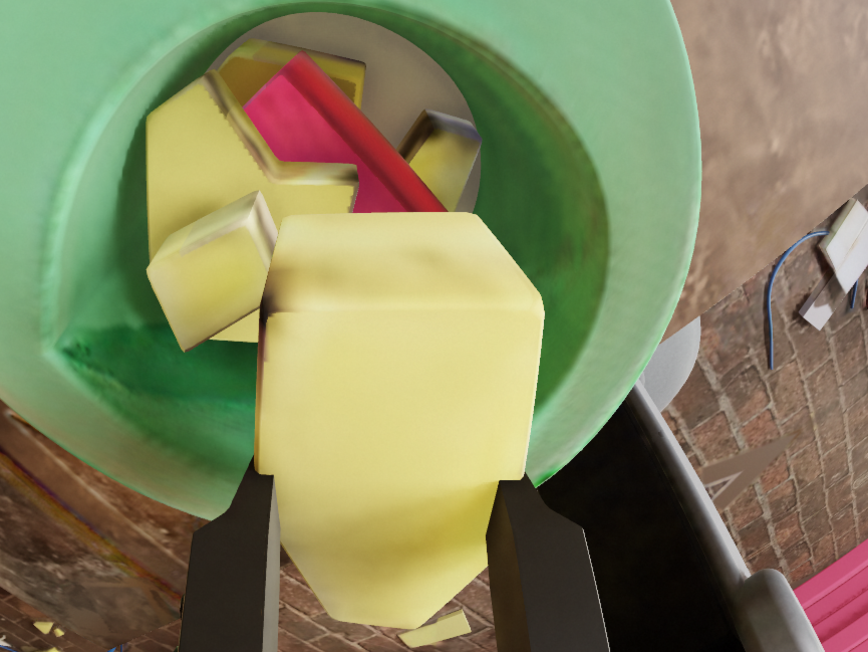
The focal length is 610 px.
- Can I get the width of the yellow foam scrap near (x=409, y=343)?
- approx. 4.6 cm
